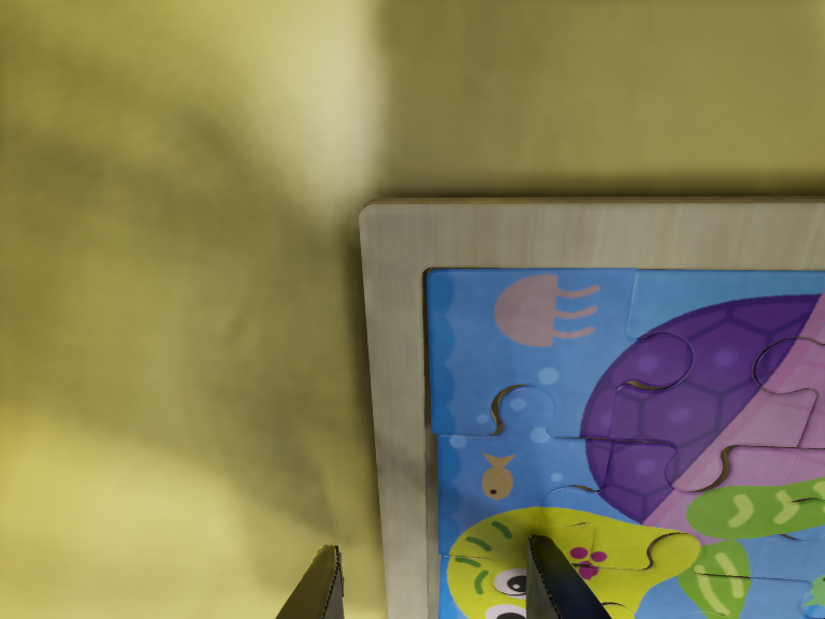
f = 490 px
**Question:** Tell me the along-axis distance from the gripper's tips to the surface at [47, 206].
**Answer:** 11 mm

**Question:** I need the approach-axis distance from the fingertips to the surface at [124, 91].
**Answer:** 9 mm

**Question:** my fingertips and the surface at [437, 164]: how far apart?
**Answer:** 73 mm

**Question:** Say whether I should move up or down, in my camera's view, to point at the surface at [124, 91].
**Answer:** up

**Question:** Seen from my wrist camera, is the surface at [47, 206] above or below my line, and how far?
**Answer:** 66 mm up

**Question:** Do we move right or left to line up with the surface at [124, 91]?
**Answer:** left

**Question:** Give the horizontal offset in the image from the fingertips to the surface at [47, 206].
**Answer:** 62 mm left

